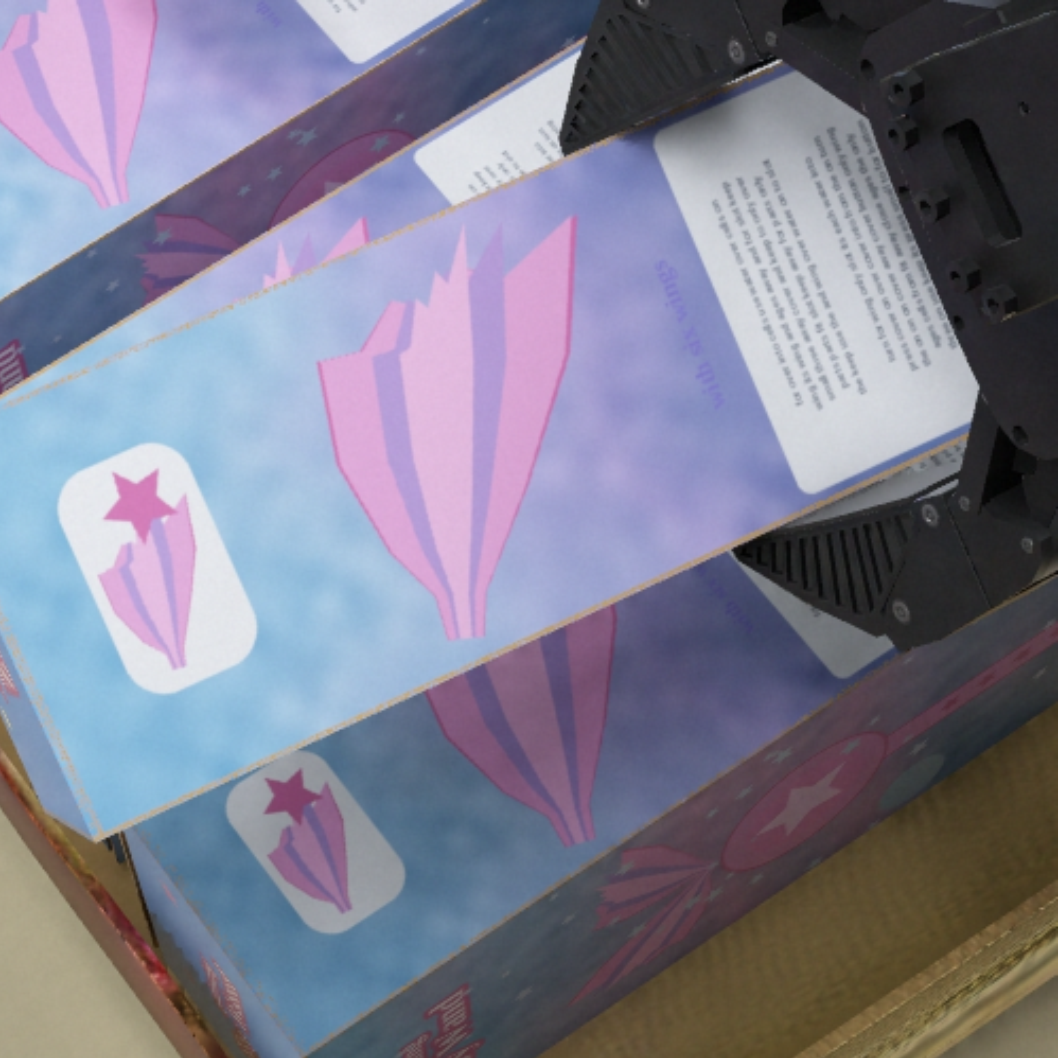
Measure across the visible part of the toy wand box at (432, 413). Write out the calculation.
Physical span: about 8.5 cm
Edge pixels: (357, 248), (535, 639)
Span in pixels = sqrt((535 - 357)^2 + (639 - 248)^2) = 430 px
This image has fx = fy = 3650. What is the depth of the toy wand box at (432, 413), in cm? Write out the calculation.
Distance from the camera = focal length * physical span / span in pixels = 3650 * 8.5 / 430 = 72.2 cm
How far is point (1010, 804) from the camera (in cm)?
96.6
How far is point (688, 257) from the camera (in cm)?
72.9
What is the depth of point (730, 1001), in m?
0.946
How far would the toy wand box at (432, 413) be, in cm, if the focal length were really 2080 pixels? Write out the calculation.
Distance from the camera = focal length * physical span / span in pixels = 2080 * 8.5 / 430 = 41.1 cm
